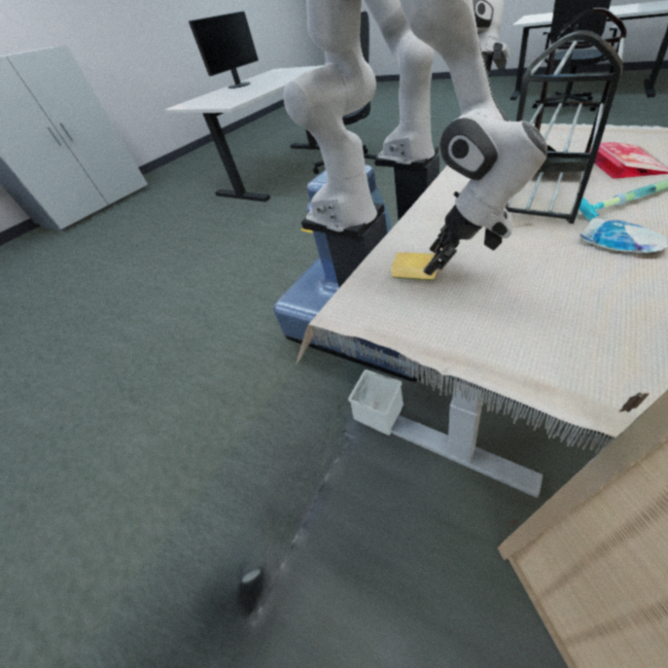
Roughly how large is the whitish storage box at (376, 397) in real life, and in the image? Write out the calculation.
True size ≈ 21.1 cm
Opposite edges: (365, 424), (386, 376)
Size in the image = √((386 − 365)² + (424 − 376)²) = 52 px
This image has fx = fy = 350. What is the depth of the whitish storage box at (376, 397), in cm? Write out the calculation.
Depth = focal length × true size ÷ size in the image = 350 × 21.1 ÷ 52 = 142.0 cm
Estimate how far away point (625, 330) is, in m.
0.653
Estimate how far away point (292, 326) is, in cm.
154.6
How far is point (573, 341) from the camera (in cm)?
64.8
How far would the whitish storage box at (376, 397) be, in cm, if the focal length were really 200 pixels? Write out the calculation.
Depth = focal length × true size ÷ size in the image = 200 × 21.1 ÷ 52 = 81.2 cm
